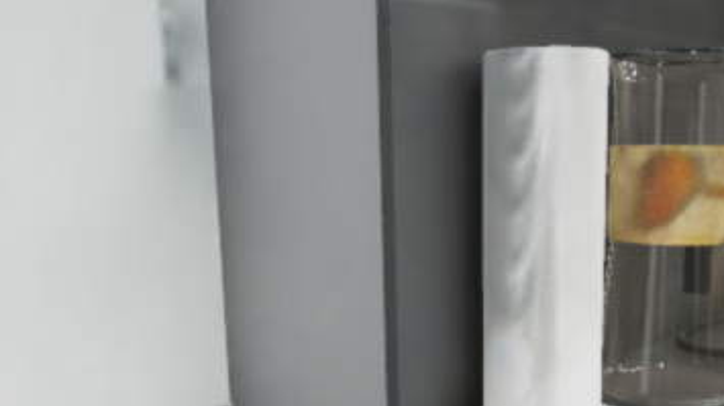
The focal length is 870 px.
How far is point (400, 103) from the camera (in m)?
0.46
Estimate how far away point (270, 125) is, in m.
0.52
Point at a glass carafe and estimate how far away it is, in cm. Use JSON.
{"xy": [682, 196], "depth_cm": 50.6}
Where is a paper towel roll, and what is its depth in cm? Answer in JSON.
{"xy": [537, 380], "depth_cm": 47.3}
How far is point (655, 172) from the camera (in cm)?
50.9
